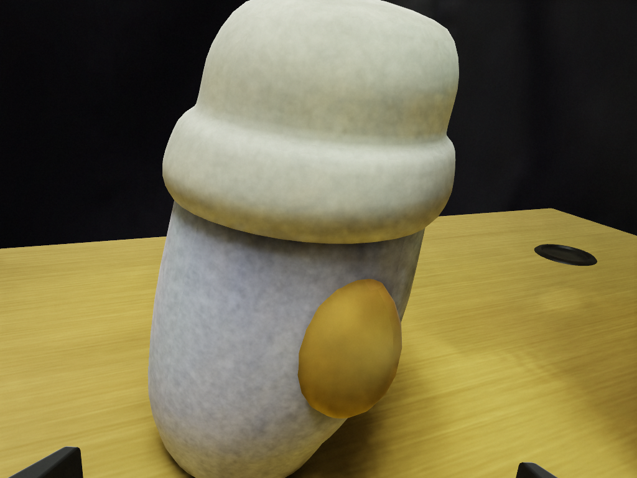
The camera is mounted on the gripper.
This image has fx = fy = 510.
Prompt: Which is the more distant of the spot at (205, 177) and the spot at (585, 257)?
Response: spot at (585, 257)

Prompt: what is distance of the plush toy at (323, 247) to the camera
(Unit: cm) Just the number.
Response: 16.0

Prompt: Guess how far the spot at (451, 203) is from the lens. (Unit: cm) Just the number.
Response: 92.8

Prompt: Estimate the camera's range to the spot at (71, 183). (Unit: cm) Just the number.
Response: 79.9

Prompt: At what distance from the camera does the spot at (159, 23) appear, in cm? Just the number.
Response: 78.2

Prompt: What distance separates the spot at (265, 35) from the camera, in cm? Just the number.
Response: 14.9

